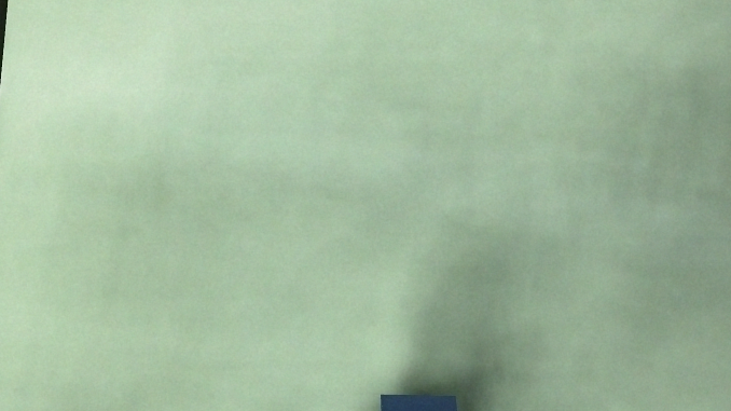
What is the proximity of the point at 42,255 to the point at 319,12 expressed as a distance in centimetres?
5.1

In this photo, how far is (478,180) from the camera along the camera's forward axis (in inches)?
6.18

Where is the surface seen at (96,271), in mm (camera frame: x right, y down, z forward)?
(-37, 9, 156)

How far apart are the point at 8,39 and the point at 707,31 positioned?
99mm

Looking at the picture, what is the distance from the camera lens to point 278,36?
161 mm

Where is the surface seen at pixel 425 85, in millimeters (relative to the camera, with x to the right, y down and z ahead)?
(8, -17, 159)

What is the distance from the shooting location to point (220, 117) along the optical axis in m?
0.16

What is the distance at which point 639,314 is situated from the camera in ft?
0.50

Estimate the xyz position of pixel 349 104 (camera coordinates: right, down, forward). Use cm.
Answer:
(-0.2, -1.4, 15.9)

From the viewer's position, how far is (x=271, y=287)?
0.509 ft

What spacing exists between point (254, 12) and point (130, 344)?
0.05m

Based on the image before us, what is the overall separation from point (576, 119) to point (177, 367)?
65mm

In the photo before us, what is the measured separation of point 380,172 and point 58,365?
51mm

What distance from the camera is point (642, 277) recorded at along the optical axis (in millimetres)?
154

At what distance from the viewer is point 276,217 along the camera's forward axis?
0.16 metres

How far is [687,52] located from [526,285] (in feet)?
0.13

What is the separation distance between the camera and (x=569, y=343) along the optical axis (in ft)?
0.50

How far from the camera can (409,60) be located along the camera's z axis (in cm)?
16.0
